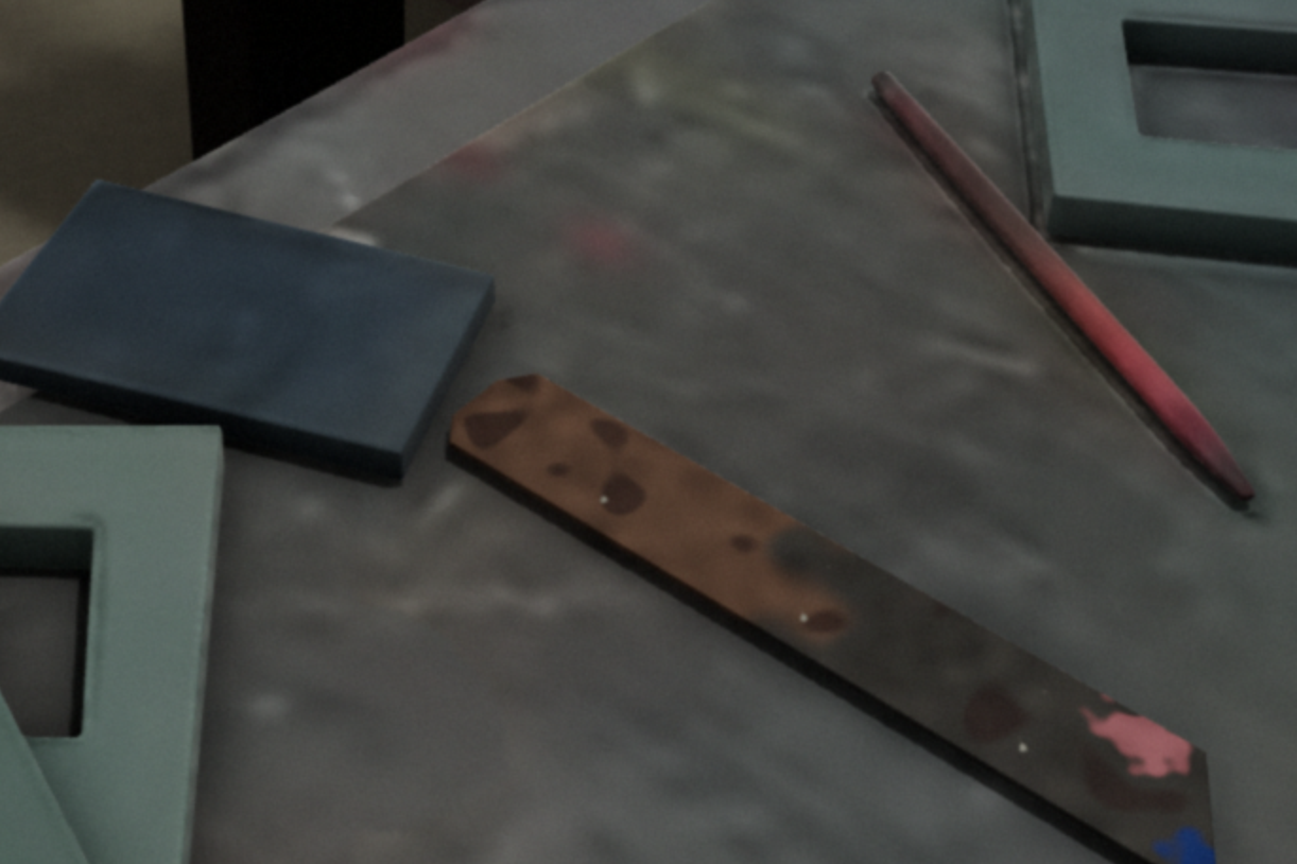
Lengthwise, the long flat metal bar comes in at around 10.5 centimetres.
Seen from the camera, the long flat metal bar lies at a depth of 28.9 centimetres.
